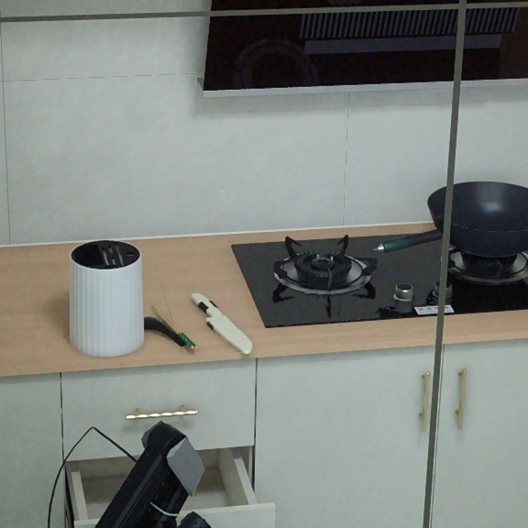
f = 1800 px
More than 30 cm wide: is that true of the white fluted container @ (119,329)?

No

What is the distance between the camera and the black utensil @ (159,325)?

377 cm

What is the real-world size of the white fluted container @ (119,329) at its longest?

24 cm

